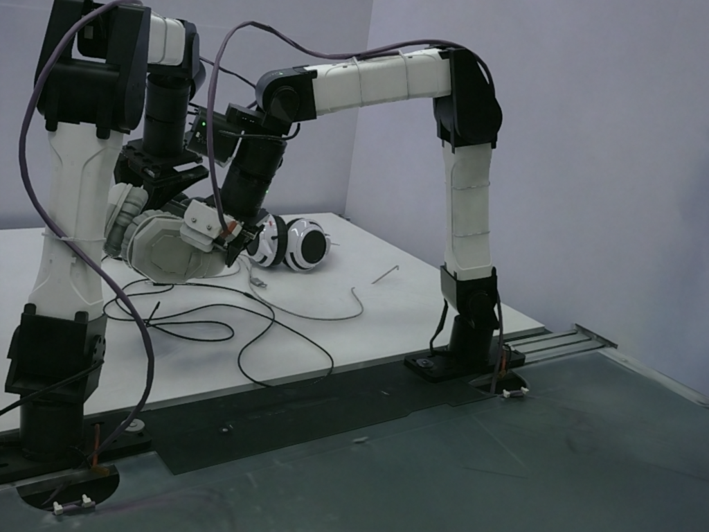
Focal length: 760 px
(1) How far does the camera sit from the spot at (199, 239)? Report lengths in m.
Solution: Somewhere near 0.90 m.
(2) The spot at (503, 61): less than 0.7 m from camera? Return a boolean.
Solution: false
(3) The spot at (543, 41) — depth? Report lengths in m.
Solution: Looks like 1.38 m.
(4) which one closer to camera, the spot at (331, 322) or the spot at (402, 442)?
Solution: The spot at (402, 442) is in front.
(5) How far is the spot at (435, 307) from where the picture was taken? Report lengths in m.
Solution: It's roughly 1.38 m from the lens.
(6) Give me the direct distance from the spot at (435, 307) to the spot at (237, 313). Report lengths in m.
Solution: Approximately 0.36 m.
